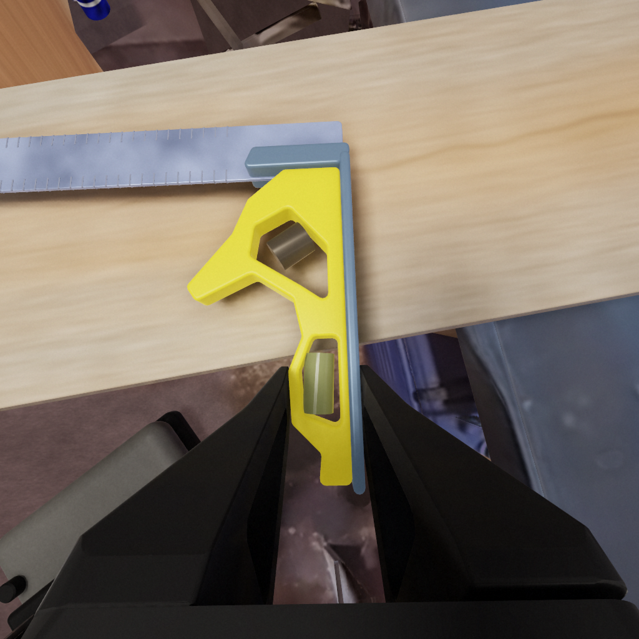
Can you tell me which is farther away, point x=112, y=66 or point x=453, y=580?
point x=112, y=66
Need depth of point x=454, y=444 from the camera.
62 mm
How far back from the lens is point x=540, y=427?
157 mm
Please determine how far apart point x=359, y=205 and point x=601, y=473 are.
174 mm
